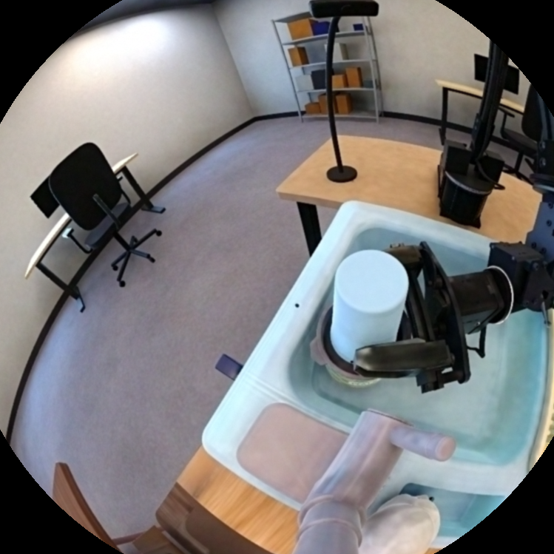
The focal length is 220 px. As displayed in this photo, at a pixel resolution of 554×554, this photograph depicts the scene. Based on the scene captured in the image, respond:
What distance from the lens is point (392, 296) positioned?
0.266 ft

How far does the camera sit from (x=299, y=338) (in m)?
0.151

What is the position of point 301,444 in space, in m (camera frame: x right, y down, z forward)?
(0.013, 0.094, 0.097)

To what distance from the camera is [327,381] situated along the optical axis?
17.5cm

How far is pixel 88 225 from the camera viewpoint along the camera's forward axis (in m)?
1.102

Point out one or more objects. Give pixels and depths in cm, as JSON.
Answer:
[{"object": "light blue cup", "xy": [360, 306], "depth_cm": 8.3}, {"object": "toy faucet knob", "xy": [410, 440], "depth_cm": 4.6}]

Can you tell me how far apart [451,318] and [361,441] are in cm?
8.6

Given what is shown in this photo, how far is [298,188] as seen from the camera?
1.510 ft

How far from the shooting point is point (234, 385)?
0.140 m

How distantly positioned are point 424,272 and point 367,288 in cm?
8.3

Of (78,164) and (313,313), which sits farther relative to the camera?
(78,164)

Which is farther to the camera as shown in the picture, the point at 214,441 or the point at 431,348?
the point at 214,441

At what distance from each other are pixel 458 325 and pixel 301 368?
11.4cm

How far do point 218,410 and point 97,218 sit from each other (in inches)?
66.67

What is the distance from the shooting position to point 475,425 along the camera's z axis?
0.102 meters

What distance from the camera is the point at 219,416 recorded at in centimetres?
12.9

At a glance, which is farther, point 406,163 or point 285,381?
point 406,163

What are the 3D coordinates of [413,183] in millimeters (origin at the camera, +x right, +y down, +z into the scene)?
(295, -201, 379)
